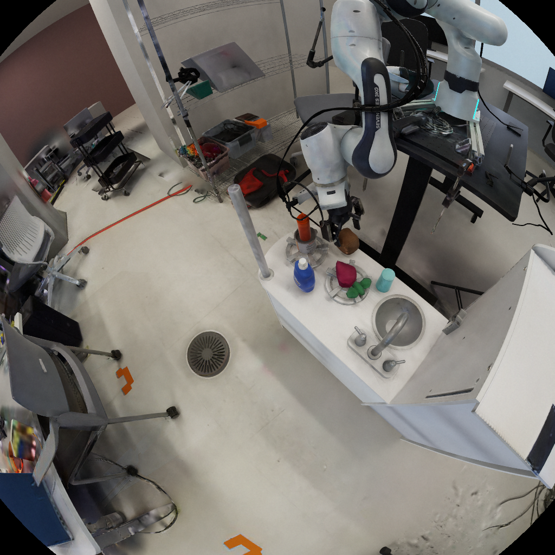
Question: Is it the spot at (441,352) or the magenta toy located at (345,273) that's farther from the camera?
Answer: The magenta toy located at (345,273)

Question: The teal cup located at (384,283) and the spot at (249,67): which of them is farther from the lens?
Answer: The spot at (249,67)

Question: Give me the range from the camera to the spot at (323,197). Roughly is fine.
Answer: Approx. 54cm

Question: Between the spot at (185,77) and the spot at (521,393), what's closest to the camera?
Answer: The spot at (521,393)

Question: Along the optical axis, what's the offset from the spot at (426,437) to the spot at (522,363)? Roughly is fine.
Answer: Approx. -30cm

